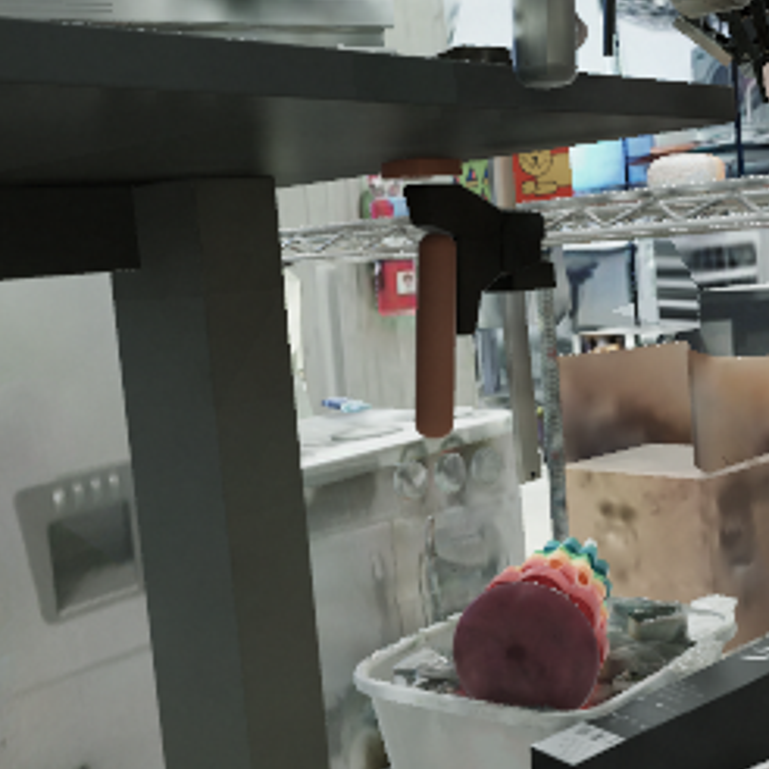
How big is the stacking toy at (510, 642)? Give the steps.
True size ~ 14.2 cm
Edges: (453, 635), (599, 653)
Size in the image = sqrt((599 - 453)**2 + (653 - 635)**2) = 147 px
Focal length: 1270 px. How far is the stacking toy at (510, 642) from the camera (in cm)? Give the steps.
Depth = focal length * true size / size in the image = 1270 * 14.2 / 147 = 122.7 cm
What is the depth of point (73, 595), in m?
1.152
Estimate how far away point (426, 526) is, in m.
1.445
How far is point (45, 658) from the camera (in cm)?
113.2
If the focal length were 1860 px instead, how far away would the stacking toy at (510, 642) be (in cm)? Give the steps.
Depth = focal length * true size / size in the image = 1860 * 14.2 / 147 = 179.7 cm
